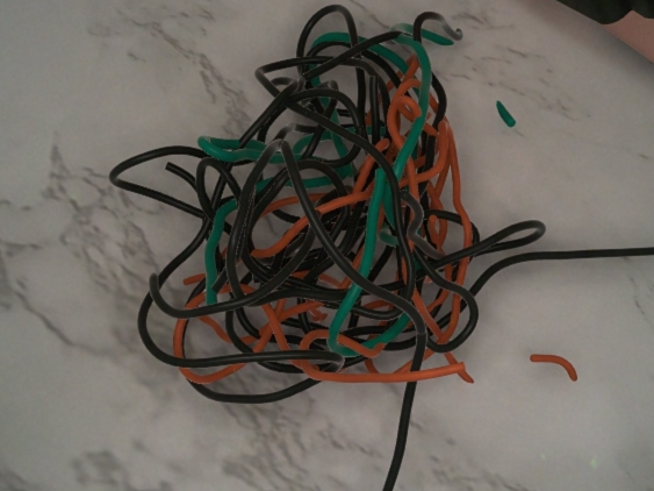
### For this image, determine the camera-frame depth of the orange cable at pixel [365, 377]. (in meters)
0.475 metres

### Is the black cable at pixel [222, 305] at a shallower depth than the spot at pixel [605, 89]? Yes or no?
Yes

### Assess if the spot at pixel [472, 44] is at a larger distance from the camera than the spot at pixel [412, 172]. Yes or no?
Yes

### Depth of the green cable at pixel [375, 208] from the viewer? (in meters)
0.523 metres

